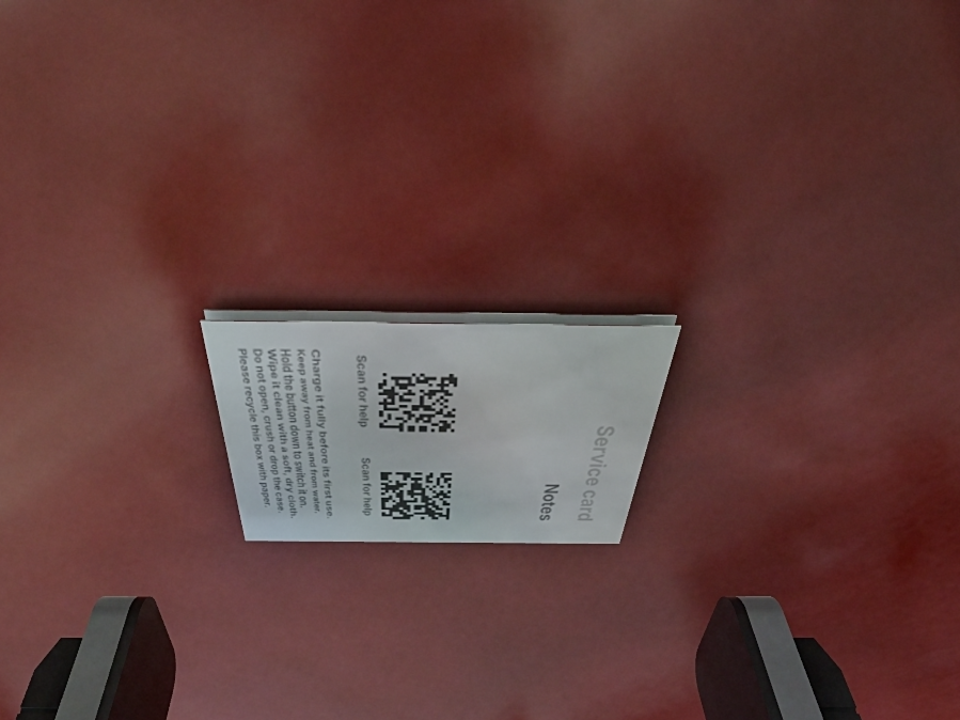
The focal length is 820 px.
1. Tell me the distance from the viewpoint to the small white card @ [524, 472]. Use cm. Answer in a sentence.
The distance between the lens and the small white card @ [524, 472] is 14.2 cm.
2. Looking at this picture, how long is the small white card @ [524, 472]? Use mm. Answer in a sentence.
Measured along its longest side, the small white card @ [524, 472] is about 71 mm.
